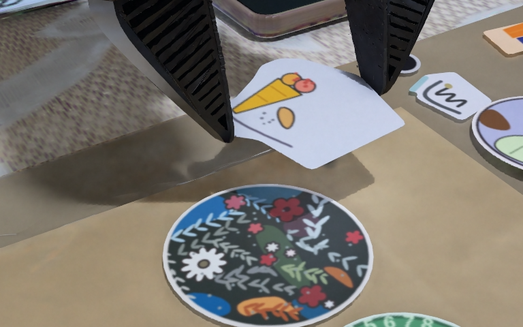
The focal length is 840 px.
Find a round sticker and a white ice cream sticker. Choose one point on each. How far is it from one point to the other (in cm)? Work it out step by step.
Round sticker: at (292, 241), depth ≈ 24.5 cm
White ice cream sticker: at (302, 120), depth ≈ 25.4 cm
Gap in the image plane ≈ 3.6 cm
Depth gap = 25.4 - 24.5 = 0.9 cm
Total distance = √(gap in the image plane² + depth gap²) = √(3.6² + 0.9²) = 3.7 cm
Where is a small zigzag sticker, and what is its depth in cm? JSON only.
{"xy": [460, 98], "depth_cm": 31.2}
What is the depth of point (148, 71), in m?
0.23
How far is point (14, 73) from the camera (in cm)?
34.2
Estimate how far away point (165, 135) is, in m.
0.30
